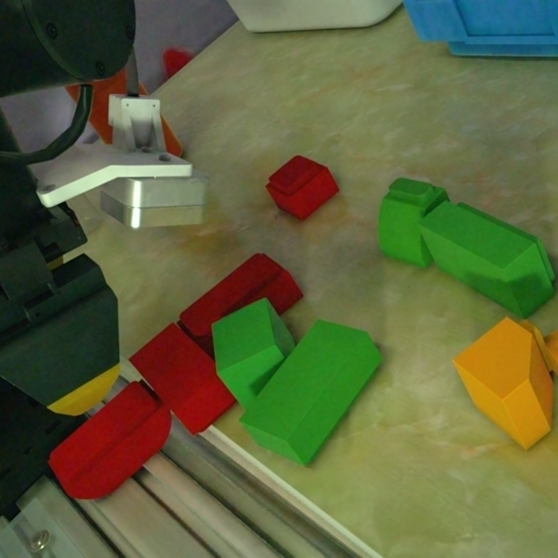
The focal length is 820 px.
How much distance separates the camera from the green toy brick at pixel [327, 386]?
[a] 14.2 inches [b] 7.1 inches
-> a
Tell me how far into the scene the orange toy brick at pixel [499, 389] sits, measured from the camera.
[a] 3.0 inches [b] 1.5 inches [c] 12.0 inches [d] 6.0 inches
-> c
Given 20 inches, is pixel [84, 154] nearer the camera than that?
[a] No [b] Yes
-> b
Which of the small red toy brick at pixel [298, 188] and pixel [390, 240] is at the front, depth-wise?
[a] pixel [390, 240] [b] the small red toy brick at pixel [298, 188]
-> a
